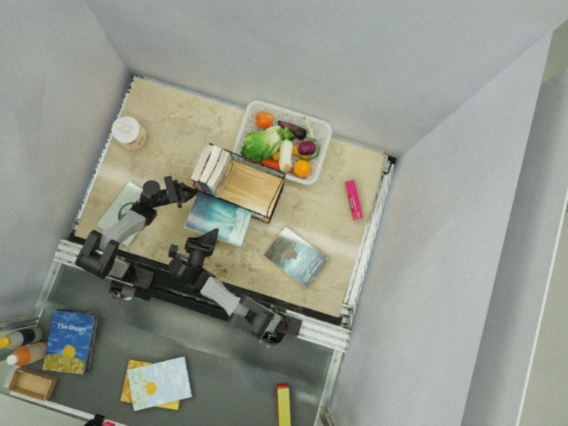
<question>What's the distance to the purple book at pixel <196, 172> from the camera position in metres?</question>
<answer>1.40</answer>
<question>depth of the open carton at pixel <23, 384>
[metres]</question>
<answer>1.61</answer>
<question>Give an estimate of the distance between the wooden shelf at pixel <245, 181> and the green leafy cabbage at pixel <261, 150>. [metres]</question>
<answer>0.16</answer>
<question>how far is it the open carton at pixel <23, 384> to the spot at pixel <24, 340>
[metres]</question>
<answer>0.23</answer>
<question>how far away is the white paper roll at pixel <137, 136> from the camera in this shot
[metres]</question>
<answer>1.67</answer>
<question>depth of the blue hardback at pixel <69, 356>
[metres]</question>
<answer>1.59</answer>
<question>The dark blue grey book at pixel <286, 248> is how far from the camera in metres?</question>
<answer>1.72</answer>
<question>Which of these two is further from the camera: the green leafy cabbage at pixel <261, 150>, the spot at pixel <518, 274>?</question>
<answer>green leafy cabbage at pixel <261, 150></answer>
